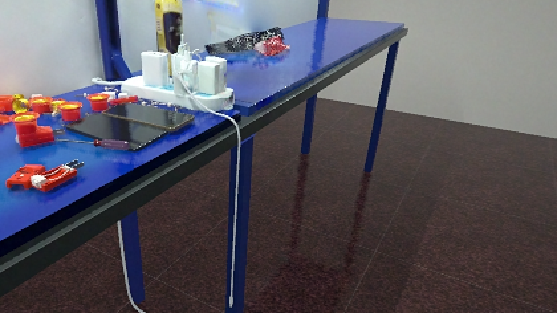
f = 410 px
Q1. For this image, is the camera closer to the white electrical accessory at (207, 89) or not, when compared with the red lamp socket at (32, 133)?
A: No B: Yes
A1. A

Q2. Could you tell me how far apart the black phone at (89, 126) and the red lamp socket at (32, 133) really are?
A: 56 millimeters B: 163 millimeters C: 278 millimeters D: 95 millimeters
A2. D

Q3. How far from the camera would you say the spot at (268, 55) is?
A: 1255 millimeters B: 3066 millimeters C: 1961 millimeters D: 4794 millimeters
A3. A

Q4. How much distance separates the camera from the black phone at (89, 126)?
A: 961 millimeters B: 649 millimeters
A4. B

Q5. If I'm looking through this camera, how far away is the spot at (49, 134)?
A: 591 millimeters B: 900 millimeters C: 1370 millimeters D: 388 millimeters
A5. A

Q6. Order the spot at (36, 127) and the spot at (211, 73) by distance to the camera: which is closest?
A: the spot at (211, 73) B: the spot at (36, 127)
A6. B

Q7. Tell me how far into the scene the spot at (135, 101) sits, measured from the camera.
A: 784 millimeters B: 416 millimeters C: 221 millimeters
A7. A

